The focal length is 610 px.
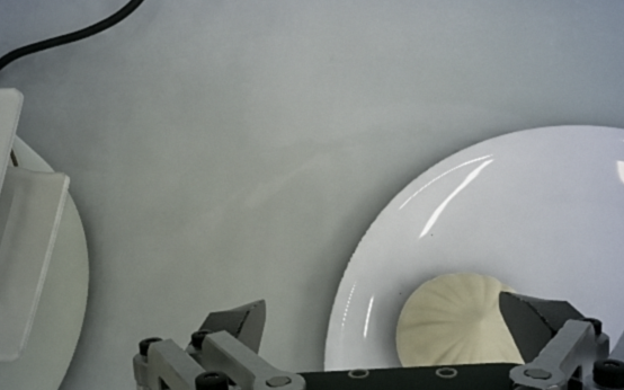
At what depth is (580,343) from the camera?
13.7 centimetres

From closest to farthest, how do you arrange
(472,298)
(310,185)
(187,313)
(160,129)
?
(472,298), (187,313), (310,185), (160,129)

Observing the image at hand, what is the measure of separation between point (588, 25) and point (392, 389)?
1.338ft

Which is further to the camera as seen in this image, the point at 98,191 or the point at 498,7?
the point at 498,7

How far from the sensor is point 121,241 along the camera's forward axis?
410 mm

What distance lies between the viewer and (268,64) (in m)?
0.46

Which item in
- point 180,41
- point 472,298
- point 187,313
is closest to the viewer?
point 472,298

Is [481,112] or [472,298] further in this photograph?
[481,112]

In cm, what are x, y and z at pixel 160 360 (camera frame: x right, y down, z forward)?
(-3.5, 3.8, 14.1)

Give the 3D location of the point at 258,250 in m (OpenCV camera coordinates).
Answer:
(-0.035, 0.036, 0.399)

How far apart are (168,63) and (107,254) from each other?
0.506 ft

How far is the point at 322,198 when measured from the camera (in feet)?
1.35

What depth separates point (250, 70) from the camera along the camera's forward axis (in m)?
0.46

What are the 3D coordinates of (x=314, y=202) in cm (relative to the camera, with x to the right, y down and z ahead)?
(0.2, 0.5, 41.0)

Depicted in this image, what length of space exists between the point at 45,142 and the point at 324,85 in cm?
20.6

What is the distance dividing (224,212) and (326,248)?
0.07m

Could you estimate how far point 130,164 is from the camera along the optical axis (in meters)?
0.43

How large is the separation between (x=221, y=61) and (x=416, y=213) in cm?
19.4

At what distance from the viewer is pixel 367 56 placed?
457 millimetres

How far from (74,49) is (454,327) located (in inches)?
14.08

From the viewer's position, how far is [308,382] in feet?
0.45

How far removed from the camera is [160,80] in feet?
1.52
